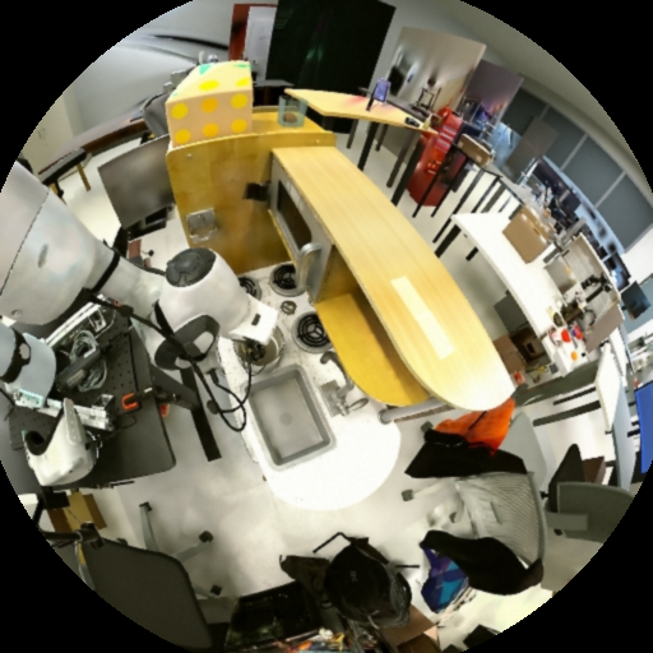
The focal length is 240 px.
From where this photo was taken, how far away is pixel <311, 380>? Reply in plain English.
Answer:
It's 65.0 cm away.
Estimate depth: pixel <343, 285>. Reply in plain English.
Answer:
It's about 45.5 cm away.
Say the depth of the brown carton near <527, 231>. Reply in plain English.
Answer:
I'd say 111.2 cm.
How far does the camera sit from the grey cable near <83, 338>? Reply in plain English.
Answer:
That's 38.7 cm.
